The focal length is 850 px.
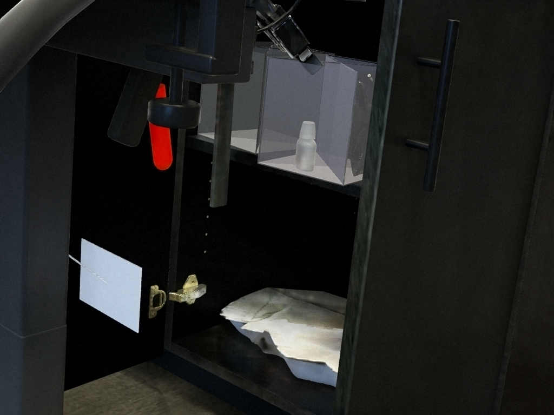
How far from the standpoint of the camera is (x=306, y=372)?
4.519 ft

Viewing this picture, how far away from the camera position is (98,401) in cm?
150.3

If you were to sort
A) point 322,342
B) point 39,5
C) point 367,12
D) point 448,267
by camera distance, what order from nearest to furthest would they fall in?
1. point 39,5
2. point 448,267
3. point 322,342
4. point 367,12

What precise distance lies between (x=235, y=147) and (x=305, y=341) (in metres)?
0.342

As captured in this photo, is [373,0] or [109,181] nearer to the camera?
[109,181]

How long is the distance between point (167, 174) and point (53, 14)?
3.760 ft

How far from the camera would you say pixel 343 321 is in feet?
4.919

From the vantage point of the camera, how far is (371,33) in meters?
1.721

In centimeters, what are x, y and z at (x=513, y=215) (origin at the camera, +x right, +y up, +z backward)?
(27.5, -1.0, -99.2)

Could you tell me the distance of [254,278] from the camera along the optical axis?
163.0cm

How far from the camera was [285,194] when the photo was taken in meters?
1.638

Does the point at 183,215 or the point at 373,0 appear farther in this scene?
the point at 373,0

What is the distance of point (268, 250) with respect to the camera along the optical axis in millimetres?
1641

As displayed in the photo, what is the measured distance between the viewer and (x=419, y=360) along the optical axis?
921 mm

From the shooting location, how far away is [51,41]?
0.684m

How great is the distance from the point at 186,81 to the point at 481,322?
634 millimetres

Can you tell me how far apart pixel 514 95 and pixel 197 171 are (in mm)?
651

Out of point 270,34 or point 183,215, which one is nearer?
point 270,34

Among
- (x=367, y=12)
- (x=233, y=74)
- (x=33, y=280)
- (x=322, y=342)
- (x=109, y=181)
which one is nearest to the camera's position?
(x=233, y=74)

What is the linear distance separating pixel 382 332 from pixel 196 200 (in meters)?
0.663

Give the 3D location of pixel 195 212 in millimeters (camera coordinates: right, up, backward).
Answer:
(-139, -8, -1461)

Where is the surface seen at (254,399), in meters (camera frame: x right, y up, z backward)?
(-0.039, -0.334, -1.488)

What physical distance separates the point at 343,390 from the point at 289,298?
30.82 inches
